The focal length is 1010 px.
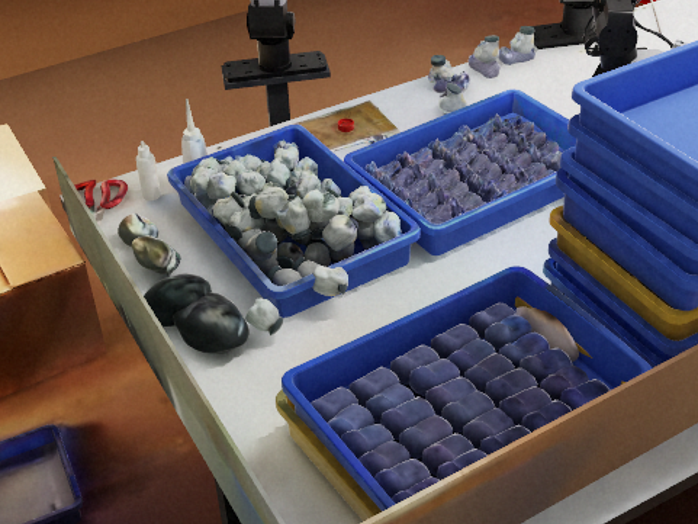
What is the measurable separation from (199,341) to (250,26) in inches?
29.43

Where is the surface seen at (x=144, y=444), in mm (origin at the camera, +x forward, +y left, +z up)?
(2272, 461, -410)

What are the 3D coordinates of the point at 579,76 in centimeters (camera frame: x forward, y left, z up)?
(195.0, -44.1, 35.8)

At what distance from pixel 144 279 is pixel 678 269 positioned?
0.768 m

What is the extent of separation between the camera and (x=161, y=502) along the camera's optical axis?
2149 millimetres

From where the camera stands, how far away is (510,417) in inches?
47.29

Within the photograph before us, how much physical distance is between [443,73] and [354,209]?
52.0cm

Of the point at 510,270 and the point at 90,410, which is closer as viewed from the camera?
the point at 510,270

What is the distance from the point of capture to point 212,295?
144.0 centimetres

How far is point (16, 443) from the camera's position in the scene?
2.214 metres

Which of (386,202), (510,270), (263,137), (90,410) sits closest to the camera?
(510,270)

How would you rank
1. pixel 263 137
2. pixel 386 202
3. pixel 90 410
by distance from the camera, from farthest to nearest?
pixel 90 410
pixel 263 137
pixel 386 202

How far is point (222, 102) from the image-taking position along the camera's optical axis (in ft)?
11.239

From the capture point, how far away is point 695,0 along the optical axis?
7.159 ft

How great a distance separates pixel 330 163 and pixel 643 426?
684 mm

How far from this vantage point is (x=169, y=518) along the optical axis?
6.948 feet

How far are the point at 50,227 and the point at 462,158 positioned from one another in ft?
3.818

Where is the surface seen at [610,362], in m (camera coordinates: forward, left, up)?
(1.264, -0.320, -0.122)

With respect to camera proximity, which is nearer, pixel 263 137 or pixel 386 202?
pixel 386 202

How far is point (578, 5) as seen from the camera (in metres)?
2.003

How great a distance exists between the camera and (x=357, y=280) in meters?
1.485

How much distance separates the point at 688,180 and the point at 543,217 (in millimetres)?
487

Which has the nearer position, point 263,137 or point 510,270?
point 510,270
